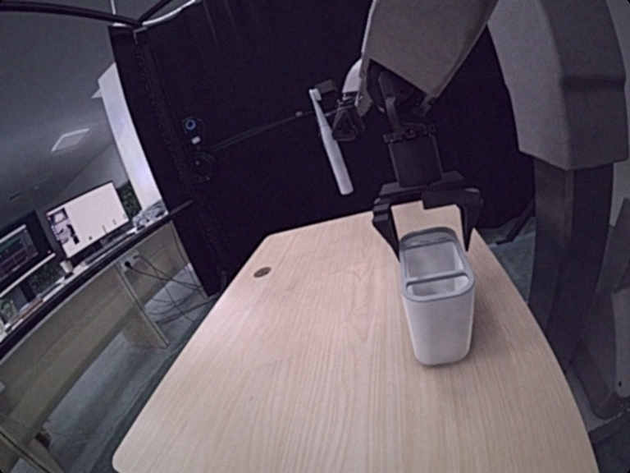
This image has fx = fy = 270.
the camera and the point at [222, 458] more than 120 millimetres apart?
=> Yes
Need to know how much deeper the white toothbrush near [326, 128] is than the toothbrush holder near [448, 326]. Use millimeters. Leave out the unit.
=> 263
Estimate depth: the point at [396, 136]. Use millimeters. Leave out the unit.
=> 270
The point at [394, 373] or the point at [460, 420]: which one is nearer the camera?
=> point at [460, 420]
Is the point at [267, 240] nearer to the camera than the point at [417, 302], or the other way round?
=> point at [417, 302]
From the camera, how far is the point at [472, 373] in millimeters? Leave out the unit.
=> 246
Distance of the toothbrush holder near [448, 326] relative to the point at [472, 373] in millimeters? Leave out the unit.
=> 79
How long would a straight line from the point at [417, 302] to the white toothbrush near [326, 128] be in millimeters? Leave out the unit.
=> 390
